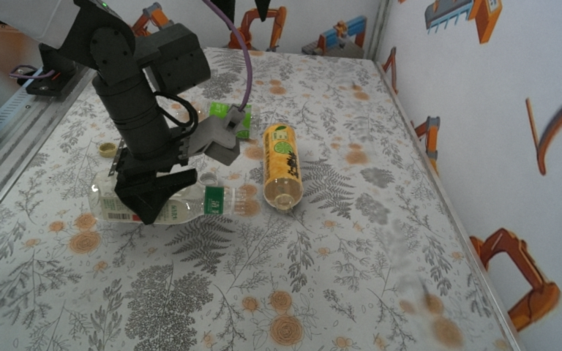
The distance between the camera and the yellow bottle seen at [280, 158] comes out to 66.8 centimetres.
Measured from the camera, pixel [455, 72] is 75.0 centimetres away.
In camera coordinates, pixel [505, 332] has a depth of 55.0 centimetres.
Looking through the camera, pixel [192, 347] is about 47.4 centimetres away.
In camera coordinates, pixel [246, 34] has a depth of 119.4 centimetres.
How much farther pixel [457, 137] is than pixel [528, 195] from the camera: 19.2 centimetres.
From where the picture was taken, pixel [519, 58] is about 57.1 centimetres away.
